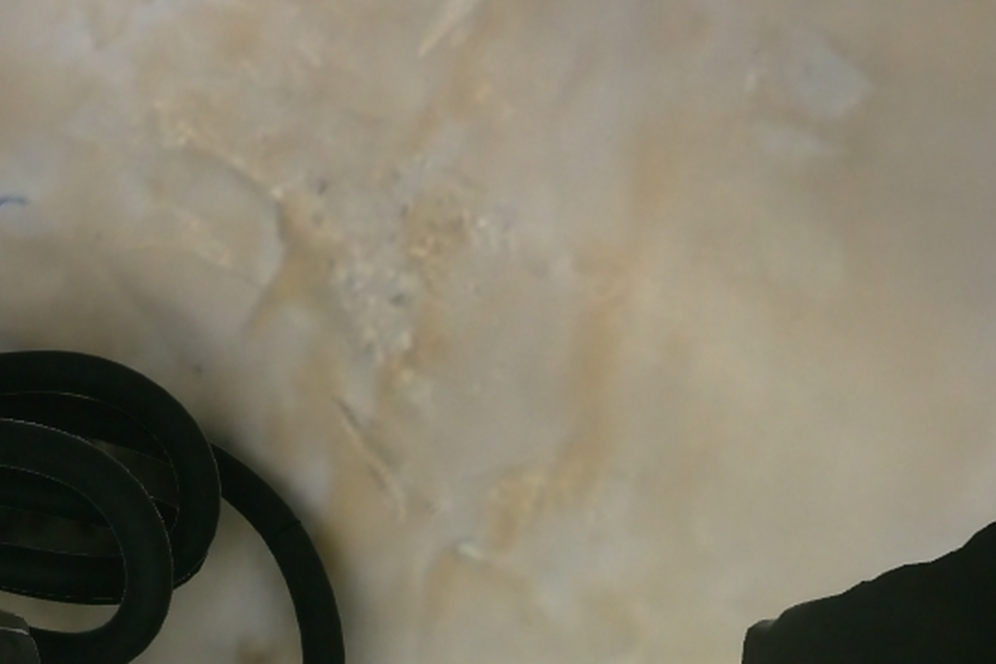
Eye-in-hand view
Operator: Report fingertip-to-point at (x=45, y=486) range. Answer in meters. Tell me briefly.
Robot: My estimate: 0.121 m.
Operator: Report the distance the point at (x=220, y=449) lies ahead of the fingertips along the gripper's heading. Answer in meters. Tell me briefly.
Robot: Approx. 0.106 m.
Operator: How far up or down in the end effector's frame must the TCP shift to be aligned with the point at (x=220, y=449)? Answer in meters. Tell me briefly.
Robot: It's 0.043 m down in the gripper's frame.
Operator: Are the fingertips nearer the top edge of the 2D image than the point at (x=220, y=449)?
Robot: No.
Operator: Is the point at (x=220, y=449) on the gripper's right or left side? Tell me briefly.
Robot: Left, as far as I can tell.
